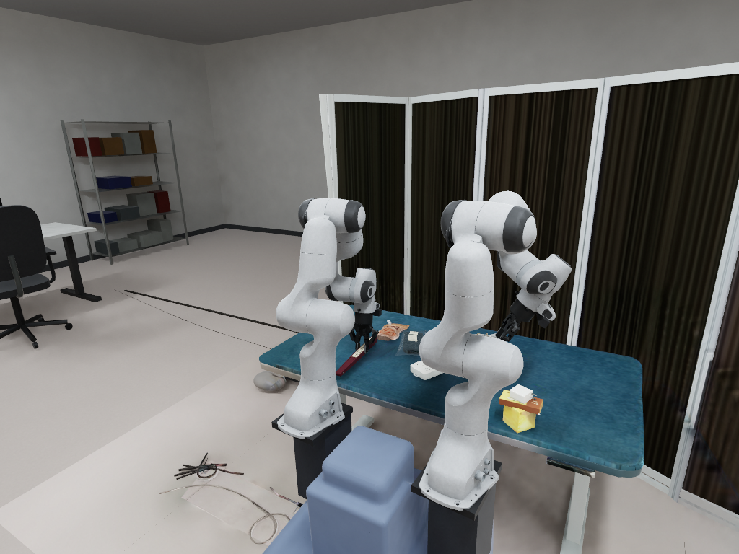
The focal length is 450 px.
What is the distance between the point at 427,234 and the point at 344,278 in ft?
3.71

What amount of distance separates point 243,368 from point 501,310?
71.48 inches

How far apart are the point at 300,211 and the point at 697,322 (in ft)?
5.22

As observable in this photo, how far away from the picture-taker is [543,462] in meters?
2.18

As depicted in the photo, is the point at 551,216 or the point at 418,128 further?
the point at 418,128

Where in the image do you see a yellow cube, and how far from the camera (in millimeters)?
[515,418], 1358 millimeters

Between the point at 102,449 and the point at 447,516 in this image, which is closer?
the point at 447,516

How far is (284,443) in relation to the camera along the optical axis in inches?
92.82

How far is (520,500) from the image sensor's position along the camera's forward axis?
77.10 inches

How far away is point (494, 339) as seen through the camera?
3.523 feet

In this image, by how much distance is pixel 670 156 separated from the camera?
5.653ft

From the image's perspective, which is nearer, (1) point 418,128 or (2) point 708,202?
(2) point 708,202

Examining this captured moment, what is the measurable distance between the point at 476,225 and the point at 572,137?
4.330 feet

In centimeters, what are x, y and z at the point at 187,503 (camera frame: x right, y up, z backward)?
(-80.9, -100.8, -198.9)

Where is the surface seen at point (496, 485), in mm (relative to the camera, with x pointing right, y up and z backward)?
(584, -957, -2045)

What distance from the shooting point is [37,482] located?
212.8cm

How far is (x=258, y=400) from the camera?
2.75 m

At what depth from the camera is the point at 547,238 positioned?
218.9 cm
